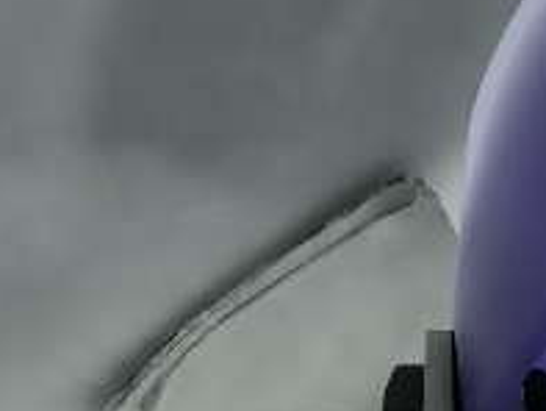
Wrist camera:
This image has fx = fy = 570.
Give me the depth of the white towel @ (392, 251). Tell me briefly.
Approximately 0.250m.
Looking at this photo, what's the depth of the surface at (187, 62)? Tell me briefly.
0.159m.
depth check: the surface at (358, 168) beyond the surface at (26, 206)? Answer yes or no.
Yes.
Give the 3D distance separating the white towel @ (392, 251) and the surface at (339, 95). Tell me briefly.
approx 0.085m
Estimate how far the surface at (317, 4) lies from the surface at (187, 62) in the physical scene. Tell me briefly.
Close to 0.040m.
